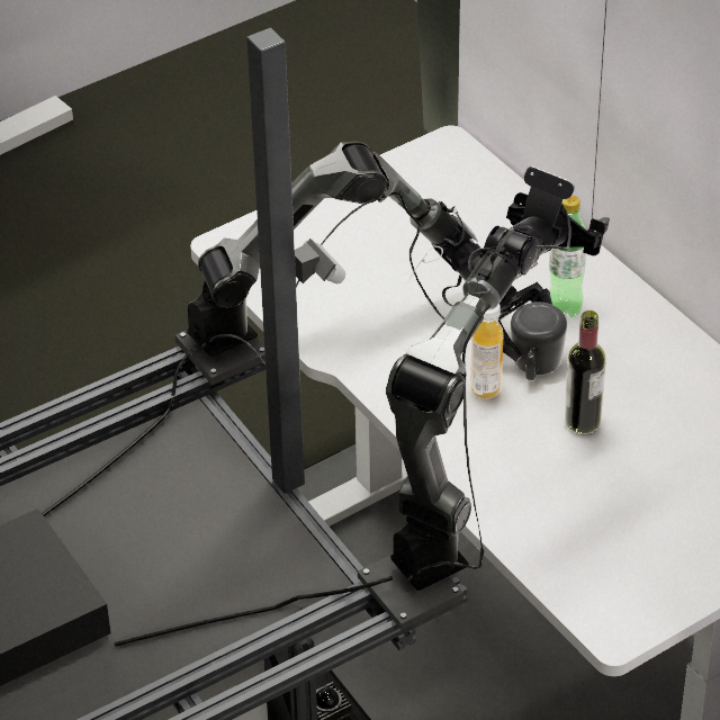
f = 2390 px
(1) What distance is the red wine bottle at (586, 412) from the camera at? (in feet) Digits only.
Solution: 12.6
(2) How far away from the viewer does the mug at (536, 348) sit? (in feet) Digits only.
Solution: 12.9
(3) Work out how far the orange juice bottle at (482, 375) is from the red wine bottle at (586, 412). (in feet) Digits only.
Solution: 0.6
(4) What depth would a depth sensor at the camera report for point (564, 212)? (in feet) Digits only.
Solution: 11.5
